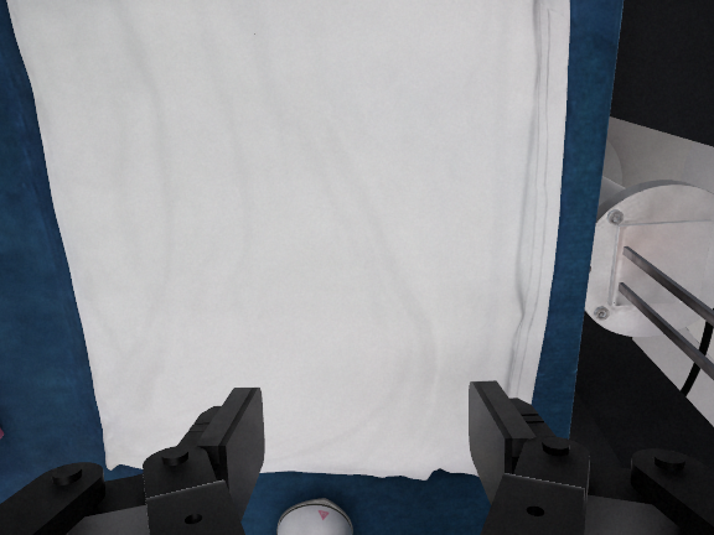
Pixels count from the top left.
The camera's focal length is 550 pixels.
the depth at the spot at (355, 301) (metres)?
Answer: The spot at (355, 301) sits about 0.443 metres away.
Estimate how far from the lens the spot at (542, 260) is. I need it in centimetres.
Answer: Approximately 43.8 centimetres.
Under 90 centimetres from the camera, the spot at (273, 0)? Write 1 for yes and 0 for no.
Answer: 1
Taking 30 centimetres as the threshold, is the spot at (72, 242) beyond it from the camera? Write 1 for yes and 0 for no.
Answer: 1
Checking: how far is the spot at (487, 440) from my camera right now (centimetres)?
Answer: 12.9 centimetres from the camera.
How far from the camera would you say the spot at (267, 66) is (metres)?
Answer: 0.377 metres, roughly.
